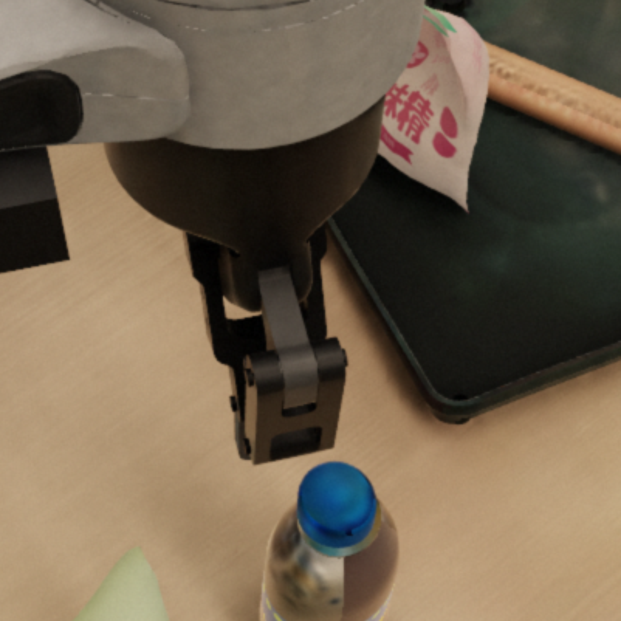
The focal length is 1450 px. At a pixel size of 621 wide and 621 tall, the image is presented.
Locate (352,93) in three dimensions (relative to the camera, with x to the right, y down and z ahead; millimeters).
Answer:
(9, -48, 328)

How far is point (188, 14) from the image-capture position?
29.5 centimetres

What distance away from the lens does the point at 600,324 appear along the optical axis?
2.558ft

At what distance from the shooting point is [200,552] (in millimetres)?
710

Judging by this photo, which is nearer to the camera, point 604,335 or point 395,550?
point 395,550

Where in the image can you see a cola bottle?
[321, 584]

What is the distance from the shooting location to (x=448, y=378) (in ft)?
2.493

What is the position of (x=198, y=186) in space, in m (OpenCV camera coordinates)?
(-0.027, -0.030, 0.356)

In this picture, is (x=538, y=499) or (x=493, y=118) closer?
(x=538, y=499)

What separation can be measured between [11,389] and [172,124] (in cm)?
45.8

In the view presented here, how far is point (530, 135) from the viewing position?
84.4 cm

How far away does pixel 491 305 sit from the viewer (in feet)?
2.571

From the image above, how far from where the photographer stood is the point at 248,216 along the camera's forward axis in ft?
1.195

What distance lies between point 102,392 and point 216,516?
0.092 metres

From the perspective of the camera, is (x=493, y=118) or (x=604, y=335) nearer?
(x=604, y=335)

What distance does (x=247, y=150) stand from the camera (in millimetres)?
342

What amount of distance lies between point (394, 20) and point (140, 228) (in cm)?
50.2

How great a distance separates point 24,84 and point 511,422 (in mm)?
486
